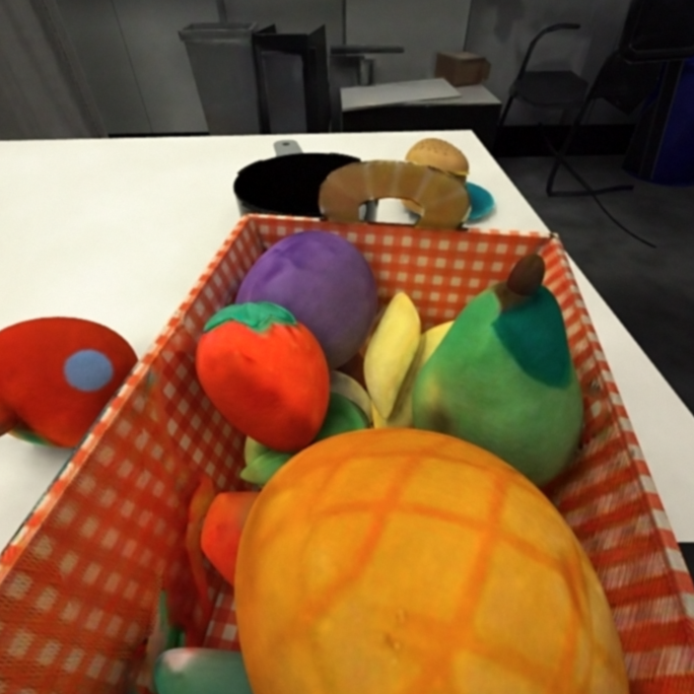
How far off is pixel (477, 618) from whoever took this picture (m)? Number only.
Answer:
0.070
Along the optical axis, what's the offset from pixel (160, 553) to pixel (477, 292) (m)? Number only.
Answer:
0.087
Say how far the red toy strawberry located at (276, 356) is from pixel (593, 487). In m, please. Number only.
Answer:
0.120
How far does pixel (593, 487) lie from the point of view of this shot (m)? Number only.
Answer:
0.144
